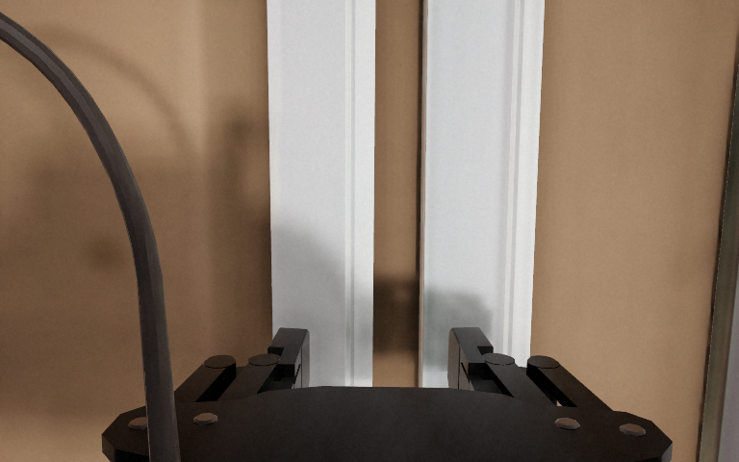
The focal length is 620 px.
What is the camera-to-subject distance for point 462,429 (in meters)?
0.100

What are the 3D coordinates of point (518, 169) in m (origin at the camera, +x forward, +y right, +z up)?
(0.174, 0.042, 0.017)

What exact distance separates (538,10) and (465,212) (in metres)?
0.059

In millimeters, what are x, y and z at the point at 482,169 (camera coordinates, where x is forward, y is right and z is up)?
(176, 32, 17)

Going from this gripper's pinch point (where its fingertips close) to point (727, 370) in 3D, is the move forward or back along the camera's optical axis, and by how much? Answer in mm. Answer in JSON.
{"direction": "forward", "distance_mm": 20}

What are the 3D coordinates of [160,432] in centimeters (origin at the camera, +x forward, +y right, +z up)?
(6.7, -2.3, -2.2)

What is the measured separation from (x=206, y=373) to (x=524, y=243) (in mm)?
95

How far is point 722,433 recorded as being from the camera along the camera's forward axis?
0.194 meters

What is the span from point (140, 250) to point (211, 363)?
6.7 centimetres

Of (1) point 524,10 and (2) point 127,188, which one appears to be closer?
(2) point 127,188

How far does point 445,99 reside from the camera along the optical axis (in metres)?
0.177

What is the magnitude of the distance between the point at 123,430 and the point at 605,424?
79 mm

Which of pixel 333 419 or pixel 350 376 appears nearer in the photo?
pixel 333 419

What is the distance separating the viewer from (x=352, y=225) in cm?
17.6

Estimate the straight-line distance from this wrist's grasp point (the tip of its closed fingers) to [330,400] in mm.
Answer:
62

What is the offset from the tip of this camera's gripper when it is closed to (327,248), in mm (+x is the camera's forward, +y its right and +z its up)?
(7, -15, 30)

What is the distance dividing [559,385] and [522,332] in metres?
0.054

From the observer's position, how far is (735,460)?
0.194 meters

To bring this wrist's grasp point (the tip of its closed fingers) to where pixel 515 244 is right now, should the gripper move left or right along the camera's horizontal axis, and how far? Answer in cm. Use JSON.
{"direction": "right", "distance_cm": 3.9}

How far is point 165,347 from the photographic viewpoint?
0.073 m

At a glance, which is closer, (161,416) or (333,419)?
(161,416)

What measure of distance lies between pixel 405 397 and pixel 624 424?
0.037 metres

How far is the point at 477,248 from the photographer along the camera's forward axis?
0.590 feet

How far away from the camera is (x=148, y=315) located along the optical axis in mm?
75

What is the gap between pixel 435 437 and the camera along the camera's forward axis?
0.097m

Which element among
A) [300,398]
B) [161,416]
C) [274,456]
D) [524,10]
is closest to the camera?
[161,416]

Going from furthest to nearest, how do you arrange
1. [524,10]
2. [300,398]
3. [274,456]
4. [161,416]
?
[524,10] → [300,398] → [274,456] → [161,416]
